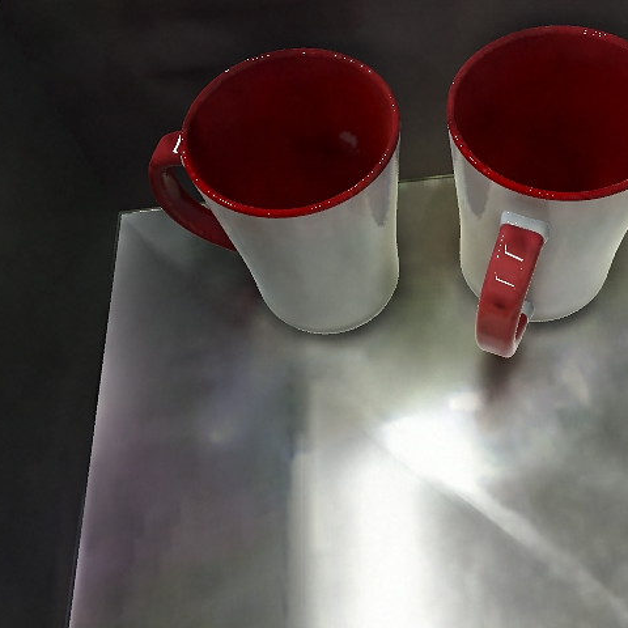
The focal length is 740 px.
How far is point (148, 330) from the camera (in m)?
0.392
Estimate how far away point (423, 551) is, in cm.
32.8
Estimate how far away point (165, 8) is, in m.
0.311
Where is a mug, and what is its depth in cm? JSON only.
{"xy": [300, 145], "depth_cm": 35.9}
